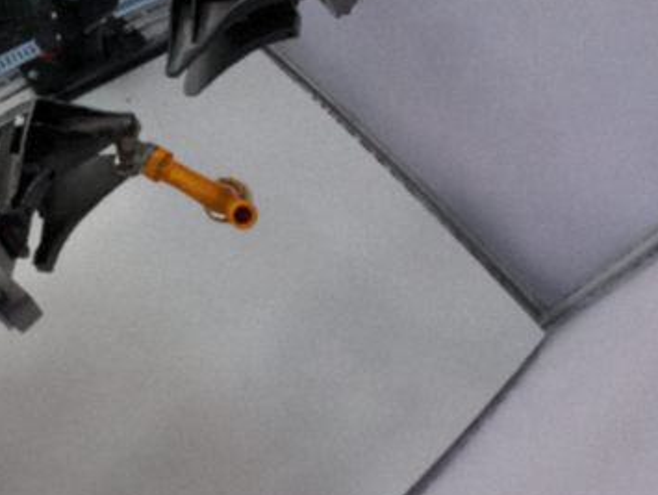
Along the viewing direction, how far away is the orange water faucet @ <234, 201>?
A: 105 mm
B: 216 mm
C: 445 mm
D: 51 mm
C
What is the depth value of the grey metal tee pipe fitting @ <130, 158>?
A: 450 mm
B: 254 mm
A
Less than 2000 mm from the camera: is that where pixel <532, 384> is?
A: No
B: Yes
B
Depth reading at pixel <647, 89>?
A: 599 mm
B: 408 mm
A
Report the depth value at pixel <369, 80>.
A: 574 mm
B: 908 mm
B
